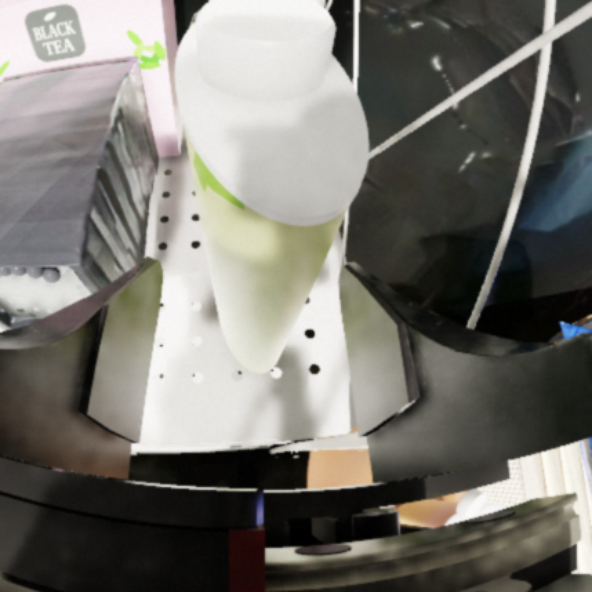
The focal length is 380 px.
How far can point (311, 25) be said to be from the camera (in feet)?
0.26

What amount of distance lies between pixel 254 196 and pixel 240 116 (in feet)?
0.08

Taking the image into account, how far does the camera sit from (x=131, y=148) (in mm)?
235

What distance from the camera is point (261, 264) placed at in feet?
0.34

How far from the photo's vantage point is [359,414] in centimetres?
12.5

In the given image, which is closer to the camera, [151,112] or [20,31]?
[20,31]

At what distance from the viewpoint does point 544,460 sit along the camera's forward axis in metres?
0.38

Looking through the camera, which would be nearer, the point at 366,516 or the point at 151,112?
the point at 366,516

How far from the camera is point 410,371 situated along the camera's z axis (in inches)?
3.43

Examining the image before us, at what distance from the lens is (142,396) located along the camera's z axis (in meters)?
0.12

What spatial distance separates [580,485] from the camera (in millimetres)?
318

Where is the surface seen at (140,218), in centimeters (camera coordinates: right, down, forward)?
(-11.4, -5.5, 26.2)

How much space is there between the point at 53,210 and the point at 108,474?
0.13 m

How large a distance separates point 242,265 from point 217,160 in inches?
1.54

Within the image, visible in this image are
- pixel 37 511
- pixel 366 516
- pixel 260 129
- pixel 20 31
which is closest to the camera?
pixel 37 511

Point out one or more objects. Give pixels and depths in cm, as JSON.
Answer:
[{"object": "green bottle", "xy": [267, 229], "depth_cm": 8.7}, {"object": "pink tea box", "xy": [17, 24], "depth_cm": 16.3}]

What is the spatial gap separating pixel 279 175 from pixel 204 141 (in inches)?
0.82

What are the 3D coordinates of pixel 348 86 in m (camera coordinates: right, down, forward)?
(0.016, -0.059, 0.098)
